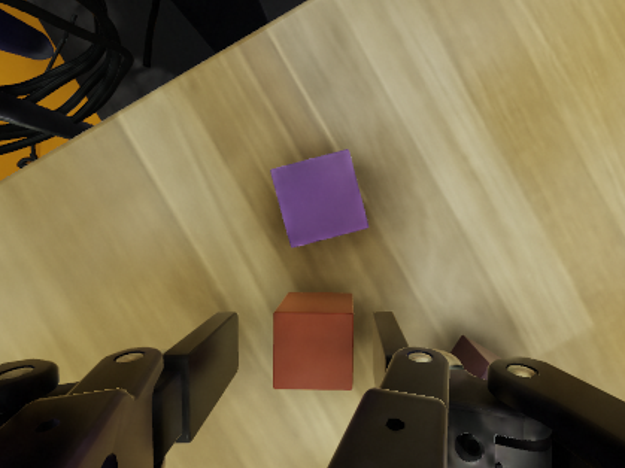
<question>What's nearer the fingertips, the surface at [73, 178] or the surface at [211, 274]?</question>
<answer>The surface at [211, 274].</answer>
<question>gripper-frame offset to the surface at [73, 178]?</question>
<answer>9.1 cm left, 5.7 cm up, 1.2 cm forward.</answer>
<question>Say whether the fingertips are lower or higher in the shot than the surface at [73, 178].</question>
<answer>Lower.</answer>
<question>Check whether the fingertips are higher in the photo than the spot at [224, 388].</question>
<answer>Yes.</answer>
